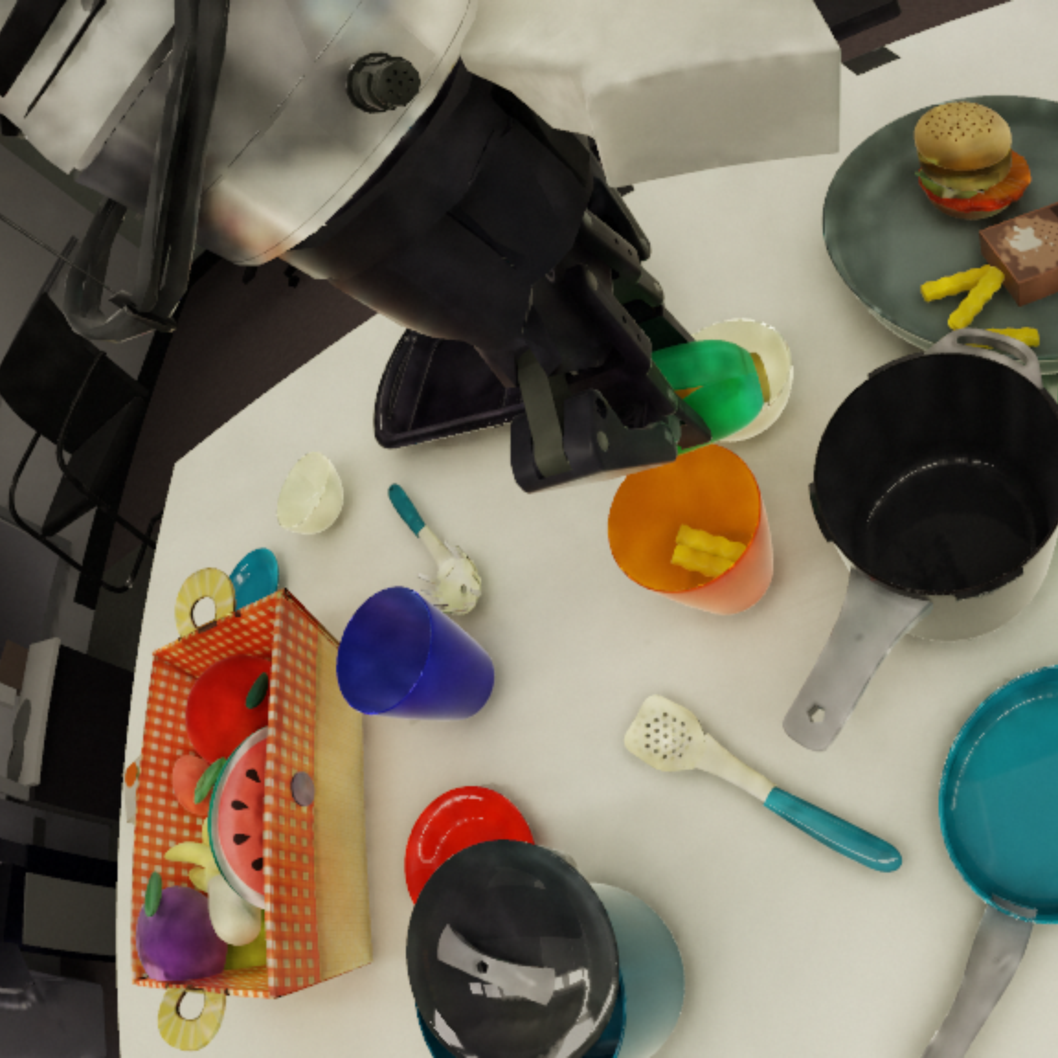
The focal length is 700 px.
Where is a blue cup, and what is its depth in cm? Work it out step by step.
Pixel: (390, 629)
Edge pixels: (338, 652), (486, 652)
Apparent size = 486 − 338 = 148 px
Real size ≈ 9.2 cm
Depth = focal length × real size ÷ apparent size = 700 × 9.2 ÷ 148 = 43.5 cm
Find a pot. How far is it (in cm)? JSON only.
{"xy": [906, 496], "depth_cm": 34.0}
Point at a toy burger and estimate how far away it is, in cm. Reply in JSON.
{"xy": [970, 171], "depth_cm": 34.3}
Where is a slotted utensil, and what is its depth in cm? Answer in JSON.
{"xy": [728, 768], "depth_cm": 32.8}
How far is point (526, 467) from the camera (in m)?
0.187
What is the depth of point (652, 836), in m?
0.341
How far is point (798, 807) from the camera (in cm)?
29.9
